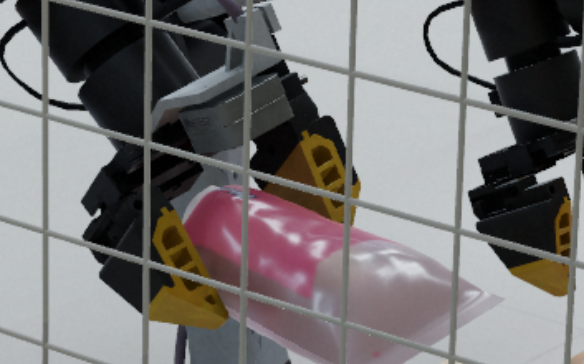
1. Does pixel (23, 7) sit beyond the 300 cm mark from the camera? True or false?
False
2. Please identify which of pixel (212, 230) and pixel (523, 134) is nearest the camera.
Out of pixel (212, 230) and pixel (523, 134), closest to the camera is pixel (212, 230).
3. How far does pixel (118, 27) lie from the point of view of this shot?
Pixel (118, 27) appears at a camera distance of 148 cm.
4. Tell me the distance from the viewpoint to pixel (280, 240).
Pixel (280, 240) sits 145 cm from the camera.
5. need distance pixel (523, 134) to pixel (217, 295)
The straight-line distance between pixel (523, 134) and pixel (217, 295) is 44 cm.
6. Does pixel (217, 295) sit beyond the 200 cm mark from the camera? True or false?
False
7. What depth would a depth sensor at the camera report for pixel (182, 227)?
The depth of pixel (182, 227) is 145 cm.
